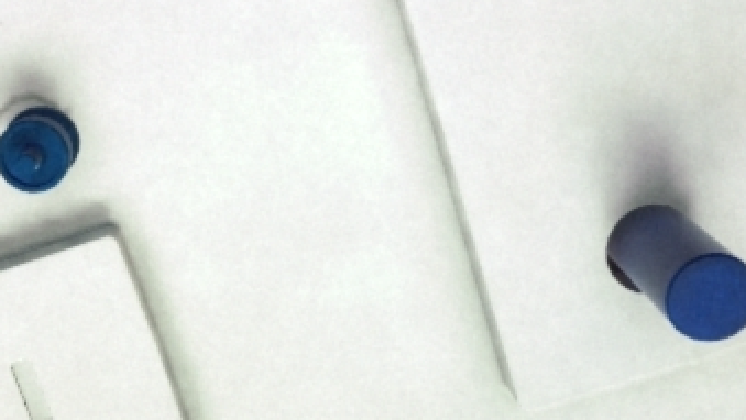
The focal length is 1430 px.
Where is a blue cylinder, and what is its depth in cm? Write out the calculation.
Location: (661, 242)
Endpoints: (652, 303), (716, 239)
Span in pixels = √((716 - 652)² + (303 - 239)²) = 91 px
Real span ≈ 1.5 cm
Depth = focal length · real span / span in pixels = 1430 · 1.5 / 91 = 23.6 cm
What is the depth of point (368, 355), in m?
0.288
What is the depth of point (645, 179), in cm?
26.6
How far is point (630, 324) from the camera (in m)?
0.274
